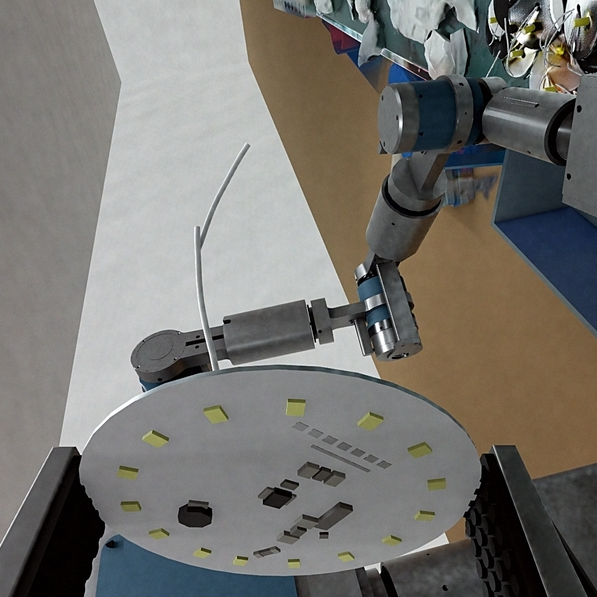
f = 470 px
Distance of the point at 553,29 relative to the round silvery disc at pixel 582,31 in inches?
2 inches.

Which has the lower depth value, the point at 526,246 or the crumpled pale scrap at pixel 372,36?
The crumpled pale scrap at pixel 372,36.

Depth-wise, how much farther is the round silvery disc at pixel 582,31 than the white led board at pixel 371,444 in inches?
15 inches.

